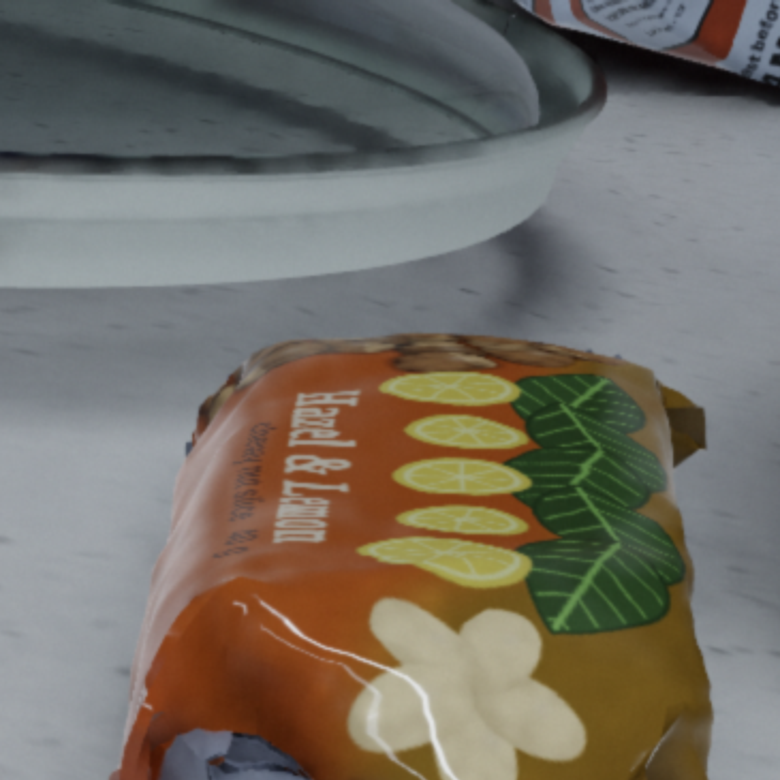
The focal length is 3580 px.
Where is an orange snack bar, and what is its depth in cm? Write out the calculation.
Position in the image: (533, 757)
Edges: (149, 593), (711, 708)
Apparent size = sqrt((711 - 149)^2 + (708 - 593)^2) = 574 px
Real size ≈ 4.1 cm
Depth = focal length * real size / apparent size = 3580 * 4.1 / 574 = 25.6 cm
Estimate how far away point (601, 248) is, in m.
0.50
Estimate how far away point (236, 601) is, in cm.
24.2
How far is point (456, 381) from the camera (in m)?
0.31
